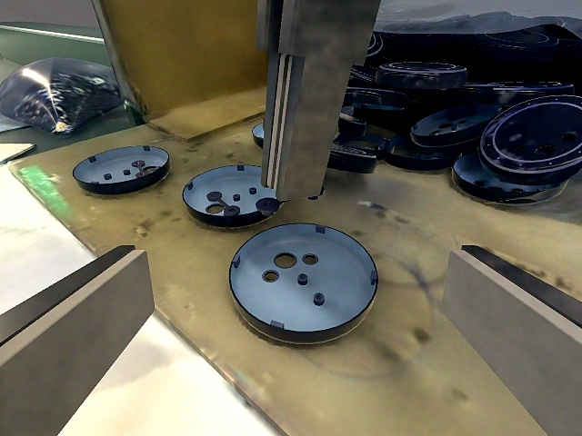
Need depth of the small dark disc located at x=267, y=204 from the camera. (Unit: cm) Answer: I'd estimate 11.9 centimetres.
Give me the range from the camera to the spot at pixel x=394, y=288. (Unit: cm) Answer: The depth is 13.6 centimetres.
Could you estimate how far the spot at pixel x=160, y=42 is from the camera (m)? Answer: Roughly 0.321 metres.
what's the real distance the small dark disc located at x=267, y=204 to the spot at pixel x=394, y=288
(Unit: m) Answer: Estimated: 0.071 metres.
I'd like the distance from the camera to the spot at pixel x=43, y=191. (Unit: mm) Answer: Looks like 208 millimetres.
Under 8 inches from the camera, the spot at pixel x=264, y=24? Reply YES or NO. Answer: YES.
